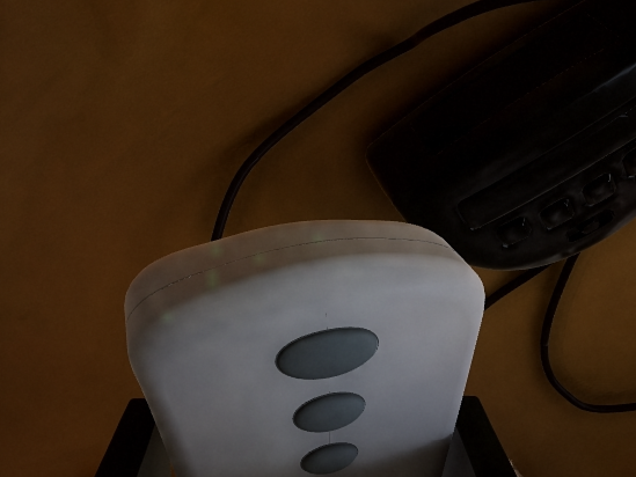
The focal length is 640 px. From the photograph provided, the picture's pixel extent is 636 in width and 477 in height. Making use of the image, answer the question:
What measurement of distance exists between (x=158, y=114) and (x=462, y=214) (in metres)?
0.106

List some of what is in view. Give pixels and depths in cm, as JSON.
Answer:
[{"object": "black corded gadget", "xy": [567, 117], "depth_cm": 18.8}, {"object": "white remote control", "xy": [377, 358], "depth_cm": 10.4}]

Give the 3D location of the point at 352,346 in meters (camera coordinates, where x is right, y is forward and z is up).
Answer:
(0.005, 0.100, -0.017)

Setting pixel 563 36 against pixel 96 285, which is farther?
pixel 96 285

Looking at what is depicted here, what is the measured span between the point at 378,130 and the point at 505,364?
0.444 ft

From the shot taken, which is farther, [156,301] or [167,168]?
[167,168]

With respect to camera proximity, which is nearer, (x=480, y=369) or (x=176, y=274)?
(x=176, y=274)

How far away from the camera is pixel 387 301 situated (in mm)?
101

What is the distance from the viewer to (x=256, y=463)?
107 millimetres

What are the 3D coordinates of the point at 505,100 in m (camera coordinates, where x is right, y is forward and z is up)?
(0.057, 0.197, 0.042)

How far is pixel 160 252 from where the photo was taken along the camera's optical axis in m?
0.245

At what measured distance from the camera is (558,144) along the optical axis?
0.193 meters

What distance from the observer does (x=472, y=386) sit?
30.2 cm

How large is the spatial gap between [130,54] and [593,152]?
0.482ft

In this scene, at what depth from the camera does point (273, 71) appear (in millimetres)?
212

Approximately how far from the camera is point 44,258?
0.240 m

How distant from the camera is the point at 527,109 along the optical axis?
0.619 ft
